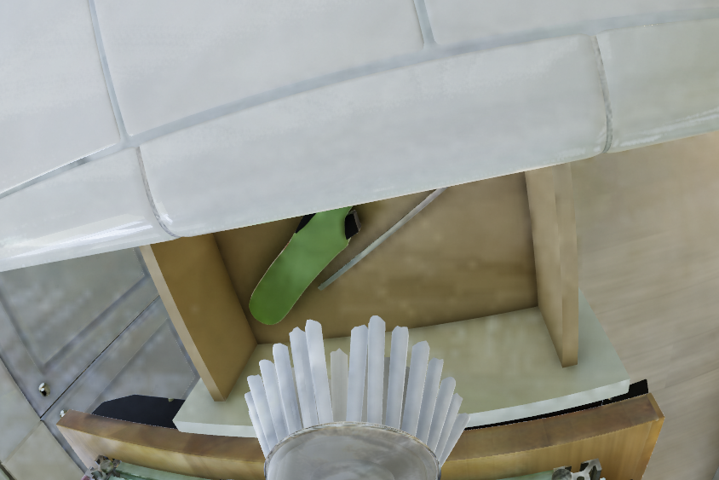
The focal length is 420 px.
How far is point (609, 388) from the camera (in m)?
0.219
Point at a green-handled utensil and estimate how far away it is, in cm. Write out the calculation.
Position in the image: (296, 273)
Edge pixels: (286, 246), (317, 274)
Size in the image = √((317 − 286)² + (274 − 246)²) = 42 px
True size ≈ 3.2 cm
Distance = focal length × true size ÷ size in the image = 420 × 3.2 ÷ 42 = 32.0 cm
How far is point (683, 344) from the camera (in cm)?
113.2
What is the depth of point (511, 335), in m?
0.299
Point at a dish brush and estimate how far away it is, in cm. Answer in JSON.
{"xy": [353, 451], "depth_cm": 8.9}
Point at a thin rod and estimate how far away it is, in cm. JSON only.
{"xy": [418, 207], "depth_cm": 30.7}
